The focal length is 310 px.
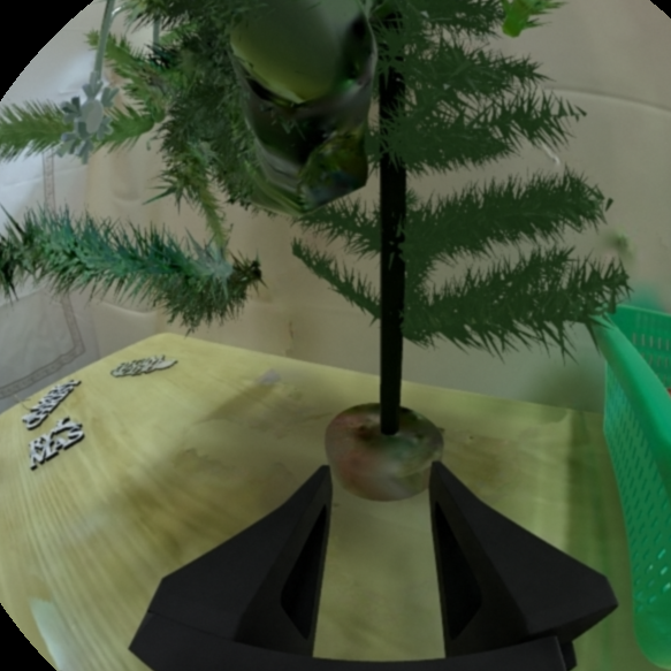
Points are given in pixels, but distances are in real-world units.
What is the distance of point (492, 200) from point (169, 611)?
0.514 ft

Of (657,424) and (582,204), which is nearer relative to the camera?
(657,424)

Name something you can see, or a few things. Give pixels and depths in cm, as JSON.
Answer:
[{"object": "small green artificial tree", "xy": [351, 6], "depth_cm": 4.7}]

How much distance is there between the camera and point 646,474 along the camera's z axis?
0.246 feet

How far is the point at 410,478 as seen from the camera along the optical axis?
0.145m

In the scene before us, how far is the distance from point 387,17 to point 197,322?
172 mm

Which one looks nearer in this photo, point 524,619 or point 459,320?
point 524,619

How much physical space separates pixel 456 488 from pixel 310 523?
4.2 cm

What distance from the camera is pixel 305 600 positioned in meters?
0.071

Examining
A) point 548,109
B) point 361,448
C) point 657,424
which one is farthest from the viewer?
point 361,448

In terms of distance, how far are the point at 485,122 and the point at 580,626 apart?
0.524 feet

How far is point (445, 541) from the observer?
0.078m

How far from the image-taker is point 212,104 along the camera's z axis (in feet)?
0.375

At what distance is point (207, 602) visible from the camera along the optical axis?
3.5 centimetres

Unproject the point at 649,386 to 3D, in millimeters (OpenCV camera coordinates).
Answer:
(113, 17, 69)

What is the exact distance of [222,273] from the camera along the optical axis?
0.122 metres

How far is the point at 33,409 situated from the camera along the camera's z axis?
266 mm

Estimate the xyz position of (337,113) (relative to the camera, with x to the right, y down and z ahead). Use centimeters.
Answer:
(-0.1, -7.1, 8.2)
